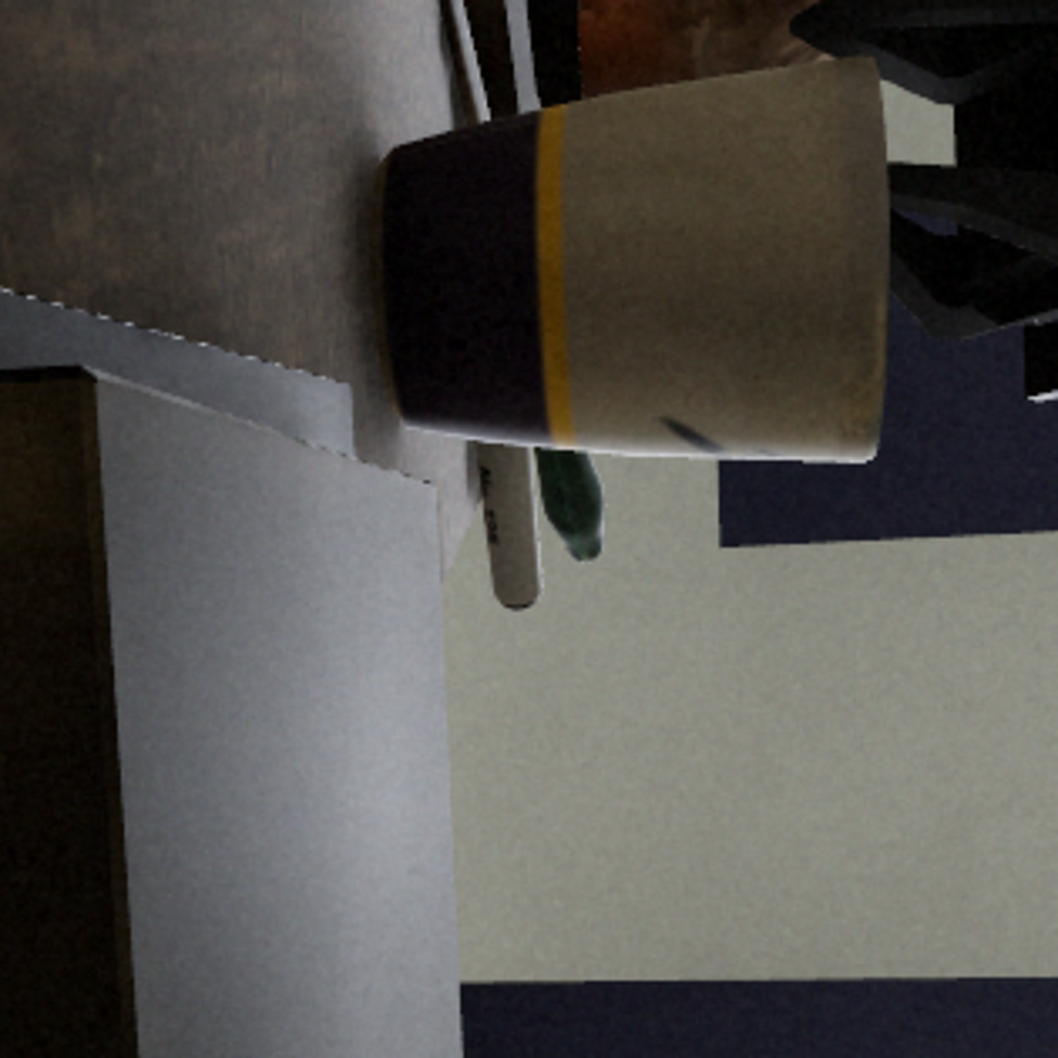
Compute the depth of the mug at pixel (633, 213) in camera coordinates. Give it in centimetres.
Its depth is about 38.6 cm.
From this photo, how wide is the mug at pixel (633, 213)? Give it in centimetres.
Approximately 10.5 cm.
